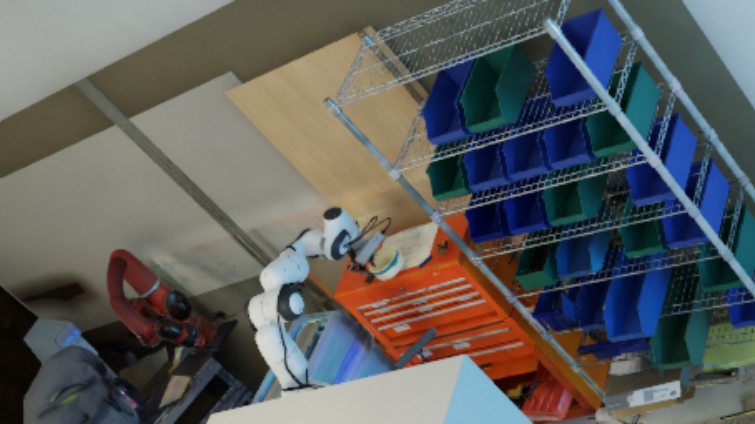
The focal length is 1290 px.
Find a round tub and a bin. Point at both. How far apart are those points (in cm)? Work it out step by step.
Round tub: pixel (383, 268), depth: about 470.4 cm
Bin: pixel (496, 102), depth: about 411.2 cm
Gap in the image plane: about 66.4 cm
Depth gap = 470.4 - 411.2 = 59.2 cm
Distance = sqrt(gap in the image plane^2 + depth gap^2) = sqrt(66.4^2 + 59.2^2) = 89.0 cm
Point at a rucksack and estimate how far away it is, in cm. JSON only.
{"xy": [88, 399], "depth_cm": 553.8}
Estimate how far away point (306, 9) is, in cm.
431.9
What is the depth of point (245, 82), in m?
4.661
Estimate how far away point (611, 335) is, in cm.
438.9
